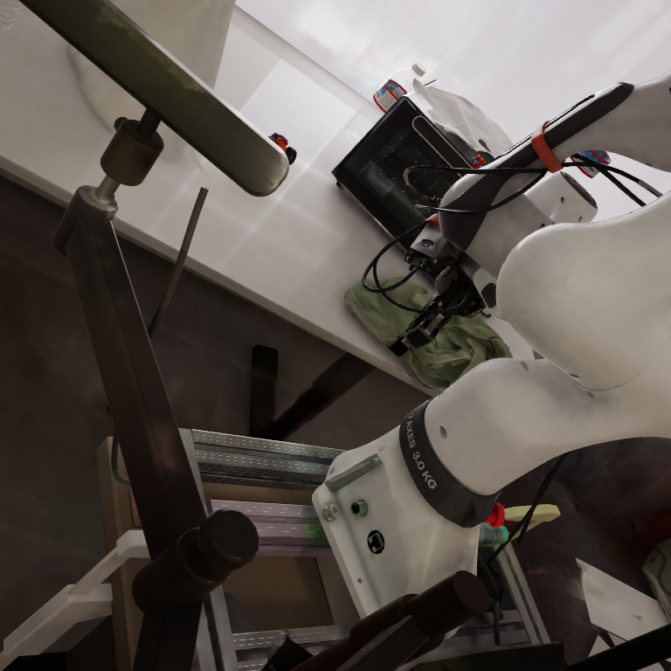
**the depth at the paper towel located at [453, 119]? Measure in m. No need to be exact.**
1.4 metres

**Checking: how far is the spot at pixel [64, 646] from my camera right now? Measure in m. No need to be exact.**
1.4 metres

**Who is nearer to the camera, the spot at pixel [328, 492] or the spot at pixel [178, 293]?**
The spot at pixel [328, 492]

